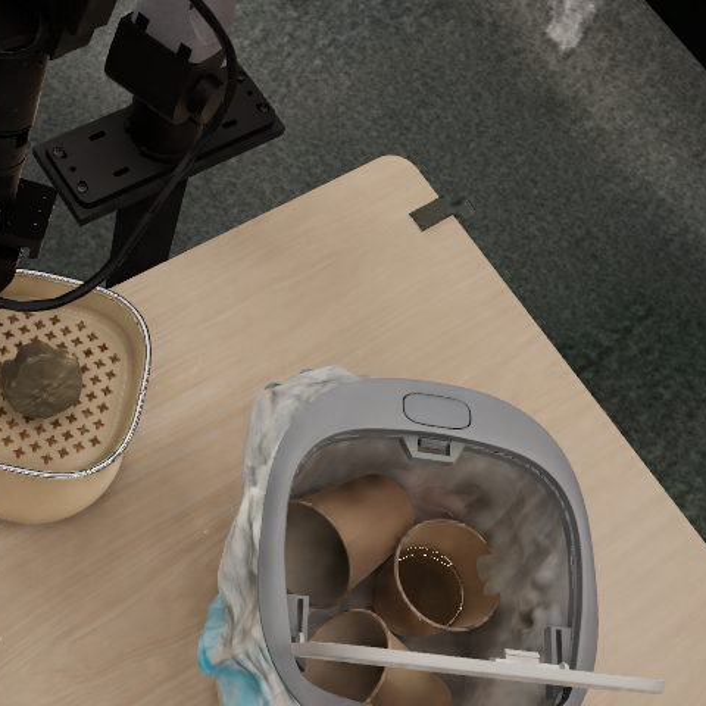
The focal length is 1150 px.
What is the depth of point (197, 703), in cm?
81.6
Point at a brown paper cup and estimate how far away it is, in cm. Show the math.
Location: (424, 578)
Endpoints: (425, 520), (440, 632)
Apparent size = √((440 - 425)² + (632 - 520)²) = 113 px
Actual size ≈ 7.1 cm
Distance = focal length × actual size / apparent size = 1150 × 7.1 / 113 = 72.3 cm
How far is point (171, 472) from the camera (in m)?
0.88
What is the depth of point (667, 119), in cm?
201.0
